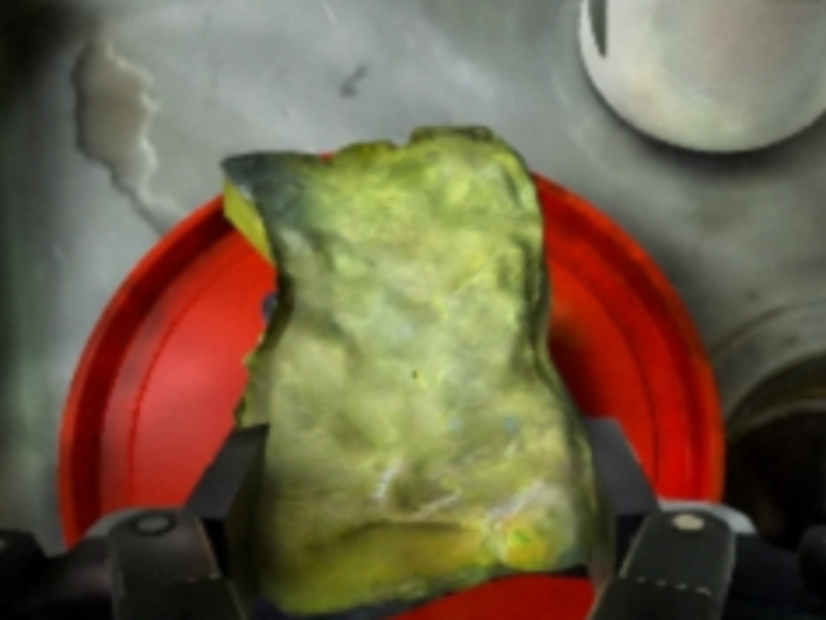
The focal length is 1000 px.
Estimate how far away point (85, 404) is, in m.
0.240
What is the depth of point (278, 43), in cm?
29.0
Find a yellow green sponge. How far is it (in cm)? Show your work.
Location: (369, 481)
Edges: (238, 399), (559, 374)
Span in pixels = √((559 − 238)² + (399 − 374)²) = 322 px
True span ≈ 5.4 cm
Depth = focal length × true span / span in pixels = 1000 × 5.4 / 322 = 16.8 cm
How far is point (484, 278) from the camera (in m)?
0.180
